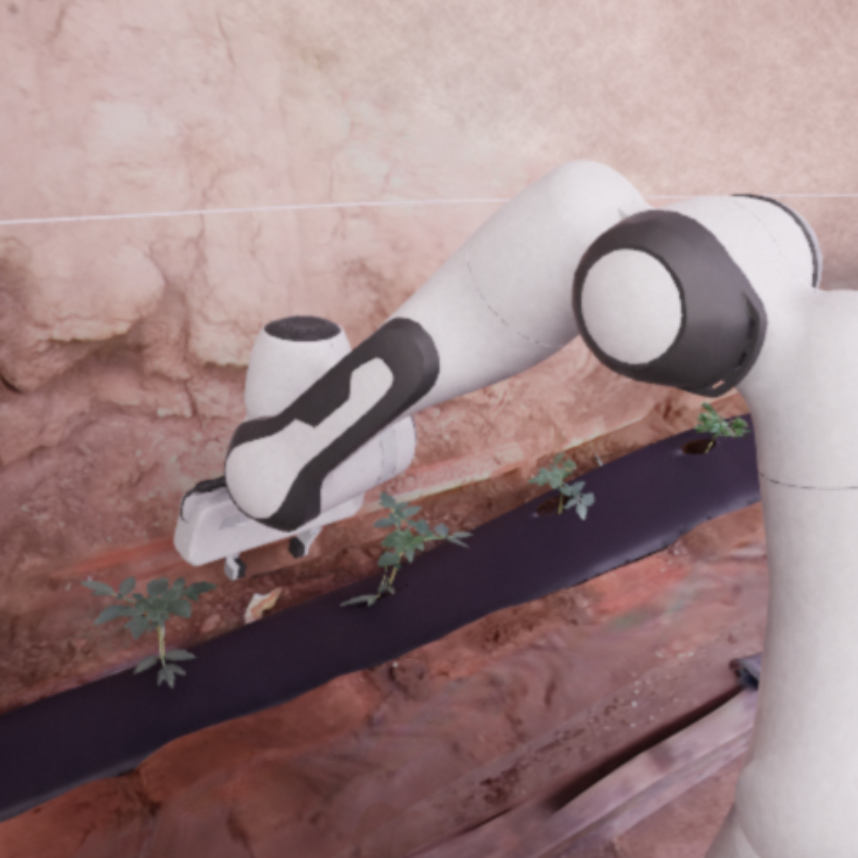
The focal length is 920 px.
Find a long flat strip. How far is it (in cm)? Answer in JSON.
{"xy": [699, 729], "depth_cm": 116.5}
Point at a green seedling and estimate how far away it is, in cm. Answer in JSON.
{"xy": [177, 606], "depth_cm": 87.2}
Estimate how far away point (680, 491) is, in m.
1.412
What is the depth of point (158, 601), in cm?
87.1
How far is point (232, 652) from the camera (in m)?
0.956
